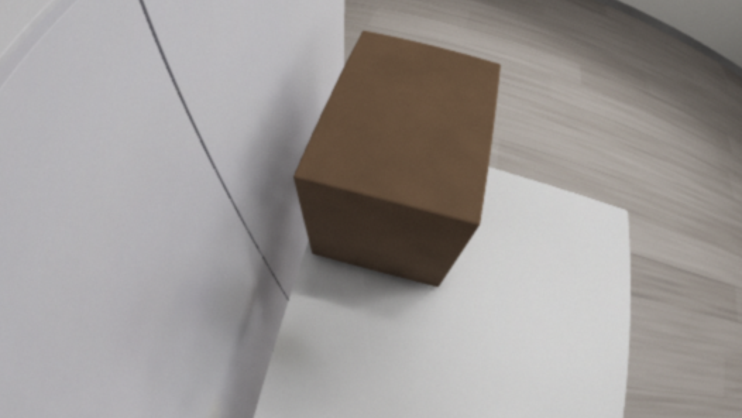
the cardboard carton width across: 19.8 centimetres
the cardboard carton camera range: 43.4 centimetres
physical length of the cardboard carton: 32.9 centimetres
